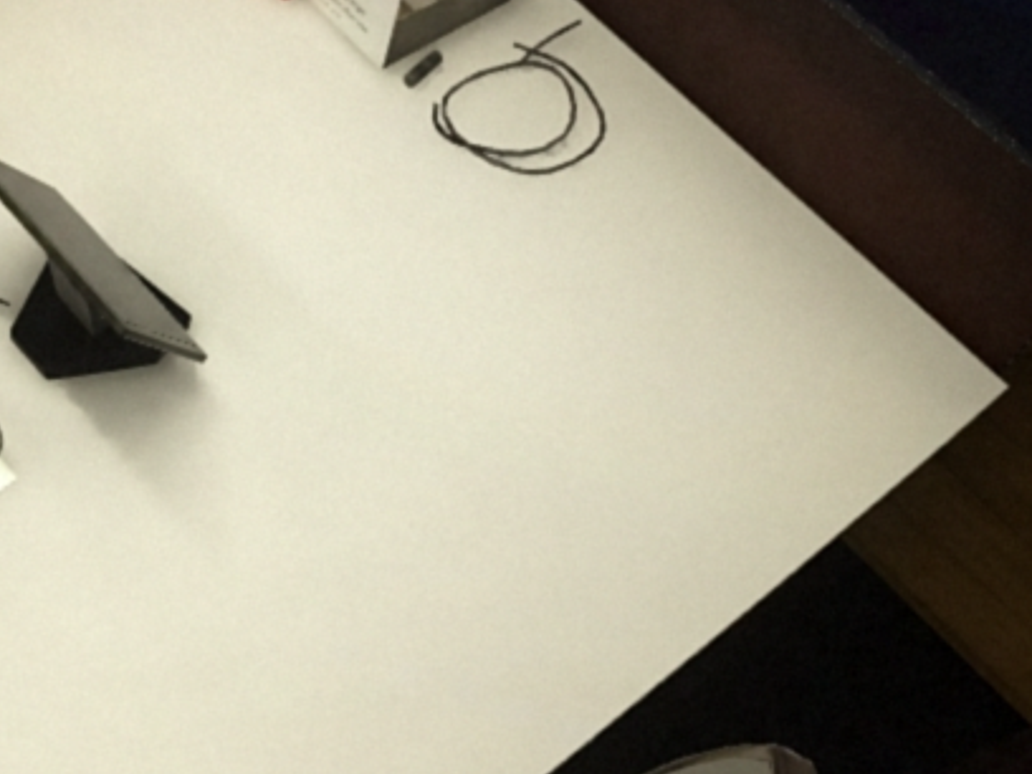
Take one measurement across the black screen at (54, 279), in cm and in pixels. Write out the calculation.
True span ≈ 12.8 cm
Opposite edges: (10, 329), (98, 233)
Apparent span = √((98 - 10)² + (329 - 233)²) = 130 px
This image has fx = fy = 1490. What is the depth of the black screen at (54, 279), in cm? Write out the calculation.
Distance from the camera = focal length · true span / apparent span = 1490 · 12.8 / 130 = 146.7 cm
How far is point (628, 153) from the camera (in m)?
1.725
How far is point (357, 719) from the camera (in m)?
1.341
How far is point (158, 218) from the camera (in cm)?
157.8
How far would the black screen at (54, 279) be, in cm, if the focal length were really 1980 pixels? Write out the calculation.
Distance from the camera = focal length · true span / apparent span = 1980 · 12.8 / 130 = 195.0 cm
